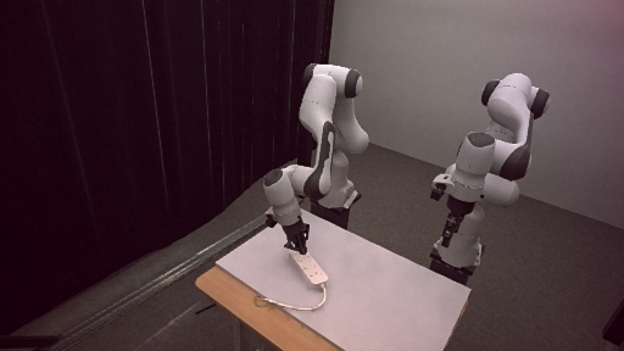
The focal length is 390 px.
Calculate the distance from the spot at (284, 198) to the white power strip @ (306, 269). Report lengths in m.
0.32 m
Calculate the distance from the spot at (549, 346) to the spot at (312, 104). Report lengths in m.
1.90 m
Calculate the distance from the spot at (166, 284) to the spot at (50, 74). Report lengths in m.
1.22 m
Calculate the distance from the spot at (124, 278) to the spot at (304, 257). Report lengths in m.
1.36 m
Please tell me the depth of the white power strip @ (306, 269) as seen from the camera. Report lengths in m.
1.39 m
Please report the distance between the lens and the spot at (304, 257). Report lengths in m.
1.45 m
